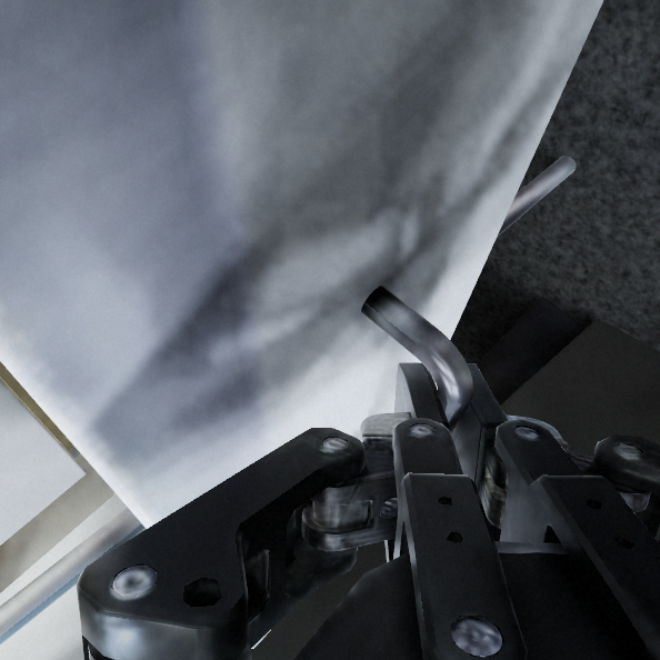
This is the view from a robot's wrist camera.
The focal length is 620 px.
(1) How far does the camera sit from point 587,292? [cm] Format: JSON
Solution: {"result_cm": 94.8}
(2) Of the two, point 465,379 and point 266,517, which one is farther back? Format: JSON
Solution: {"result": "point 465,379"}
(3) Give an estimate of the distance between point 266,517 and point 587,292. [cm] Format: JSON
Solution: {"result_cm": 94.4}
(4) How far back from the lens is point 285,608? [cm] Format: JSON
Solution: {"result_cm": 11.1}
